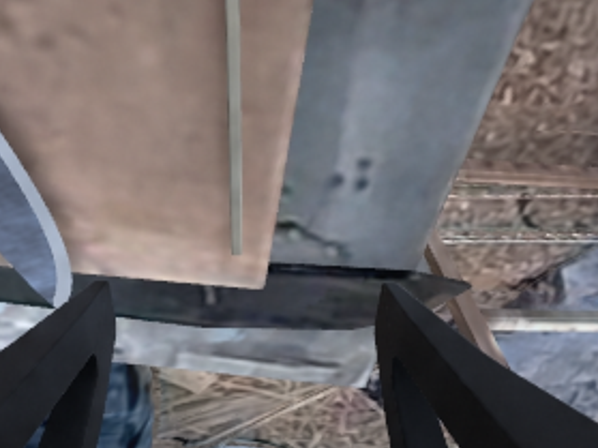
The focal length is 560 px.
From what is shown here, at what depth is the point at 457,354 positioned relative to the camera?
0.08 metres

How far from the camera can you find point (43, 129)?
15.2 cm

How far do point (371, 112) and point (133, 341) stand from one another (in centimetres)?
15.0

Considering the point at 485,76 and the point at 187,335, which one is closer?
the point at 485,76

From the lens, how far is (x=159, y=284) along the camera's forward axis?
0.23 meters

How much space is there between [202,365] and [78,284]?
74 millimetres

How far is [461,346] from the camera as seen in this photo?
0.09m

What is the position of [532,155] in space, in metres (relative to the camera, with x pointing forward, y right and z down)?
(0.504, 0.201, -0.060)

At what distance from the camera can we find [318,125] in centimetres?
19.3

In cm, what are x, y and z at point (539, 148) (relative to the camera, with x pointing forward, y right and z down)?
(50.1, 20.5, -6.5)

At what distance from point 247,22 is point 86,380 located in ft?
0.30

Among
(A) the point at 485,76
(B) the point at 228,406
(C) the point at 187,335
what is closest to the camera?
(A) the point at 485,76

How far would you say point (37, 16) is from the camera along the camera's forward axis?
0.439 feet

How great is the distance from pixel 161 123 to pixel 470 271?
0.49 metres

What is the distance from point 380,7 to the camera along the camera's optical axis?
0.17 m

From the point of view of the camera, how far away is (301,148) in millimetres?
198

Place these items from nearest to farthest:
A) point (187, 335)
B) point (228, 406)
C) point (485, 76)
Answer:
point (485, 76) → point (187, 335) → point (228, 406)

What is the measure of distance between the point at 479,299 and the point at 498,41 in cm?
48.0

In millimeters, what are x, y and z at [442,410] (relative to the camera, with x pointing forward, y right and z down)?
(82, 20, 27)

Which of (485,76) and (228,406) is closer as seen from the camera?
(485,76)

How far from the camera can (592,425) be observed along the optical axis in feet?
0.22

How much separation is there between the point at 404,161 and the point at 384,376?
0.354 feet
